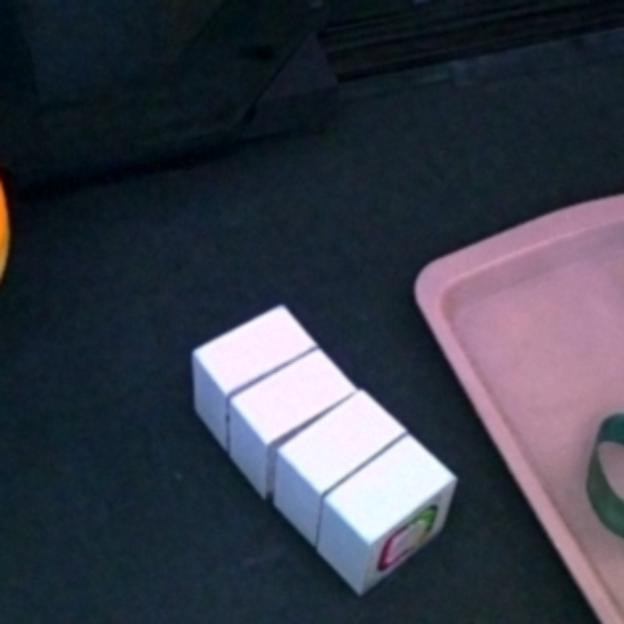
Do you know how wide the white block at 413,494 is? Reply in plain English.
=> My estimate is 5.2 cm.
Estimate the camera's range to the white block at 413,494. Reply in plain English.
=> Maybe 37.1 cm.
